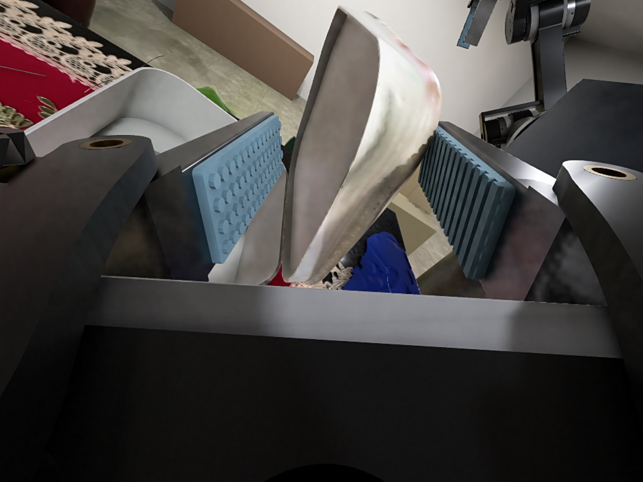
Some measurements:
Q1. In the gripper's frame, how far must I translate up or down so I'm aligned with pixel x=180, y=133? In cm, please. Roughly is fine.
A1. Down by 3 cm

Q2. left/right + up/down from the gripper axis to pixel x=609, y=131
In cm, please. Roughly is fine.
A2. Right by 28 cm; down by 4 cm

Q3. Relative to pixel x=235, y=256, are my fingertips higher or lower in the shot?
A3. Higher

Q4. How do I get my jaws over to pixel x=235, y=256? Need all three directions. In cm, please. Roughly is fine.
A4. Left by 9 cm; down by 10 cm; forward by 6 cm

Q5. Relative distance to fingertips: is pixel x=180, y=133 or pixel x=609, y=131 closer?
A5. Pixel x=180, y=133

